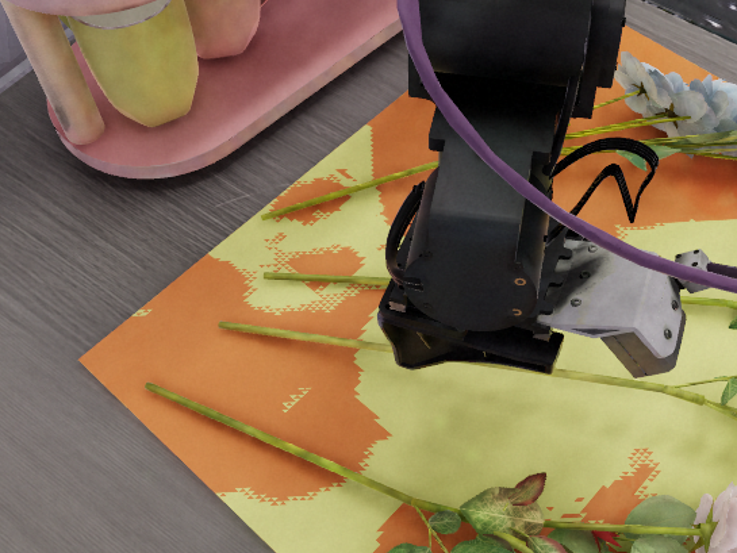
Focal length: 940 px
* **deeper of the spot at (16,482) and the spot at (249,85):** The spot at (249,85).
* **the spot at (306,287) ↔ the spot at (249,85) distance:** 7.3 inches.
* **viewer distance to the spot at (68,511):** 24.1 inches.
